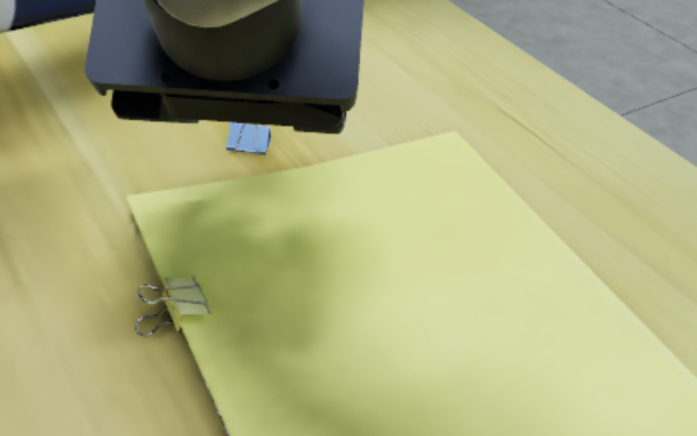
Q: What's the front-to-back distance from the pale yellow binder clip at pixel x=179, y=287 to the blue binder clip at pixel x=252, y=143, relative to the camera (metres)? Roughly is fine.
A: 0.11
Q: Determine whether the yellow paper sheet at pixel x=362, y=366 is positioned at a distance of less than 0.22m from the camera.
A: No.
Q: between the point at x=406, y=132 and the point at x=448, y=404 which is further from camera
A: point at x=406, y=132
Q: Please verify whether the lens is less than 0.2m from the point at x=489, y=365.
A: No.
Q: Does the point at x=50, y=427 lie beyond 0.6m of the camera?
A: No.
